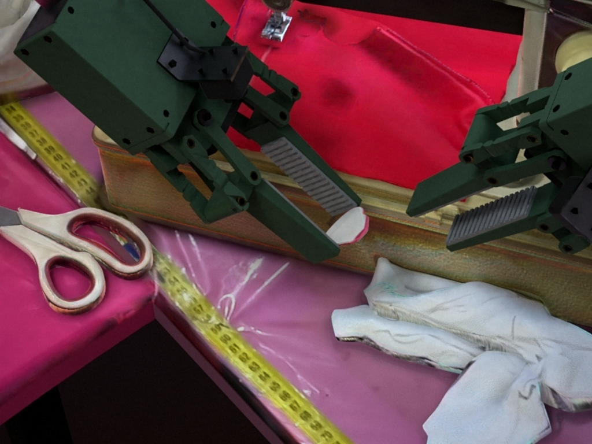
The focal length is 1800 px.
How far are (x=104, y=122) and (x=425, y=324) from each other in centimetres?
27.1

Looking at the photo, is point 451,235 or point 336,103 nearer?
point 451,235

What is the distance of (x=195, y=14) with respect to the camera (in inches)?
41.10

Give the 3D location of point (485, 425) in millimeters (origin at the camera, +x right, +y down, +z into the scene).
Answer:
(120, 128, 1131)

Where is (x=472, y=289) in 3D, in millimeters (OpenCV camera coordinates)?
(114, 44, 1162)

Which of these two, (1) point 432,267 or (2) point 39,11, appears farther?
(1) point 432,267

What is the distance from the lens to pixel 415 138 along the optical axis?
1.169 m

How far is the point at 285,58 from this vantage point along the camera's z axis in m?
1.215

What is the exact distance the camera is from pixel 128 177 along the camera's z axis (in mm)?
1223

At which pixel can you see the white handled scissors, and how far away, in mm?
[51, 232], 1232 mm

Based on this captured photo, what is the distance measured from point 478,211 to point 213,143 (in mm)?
160

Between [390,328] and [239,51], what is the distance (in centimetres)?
24.3

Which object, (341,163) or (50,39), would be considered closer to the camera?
(50,39)

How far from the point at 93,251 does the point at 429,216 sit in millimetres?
236

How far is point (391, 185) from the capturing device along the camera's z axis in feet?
3.782

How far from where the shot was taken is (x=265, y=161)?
1169mm

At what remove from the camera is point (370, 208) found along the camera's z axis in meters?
1.155

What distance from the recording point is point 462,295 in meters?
1.160

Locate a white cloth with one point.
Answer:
[496,367]
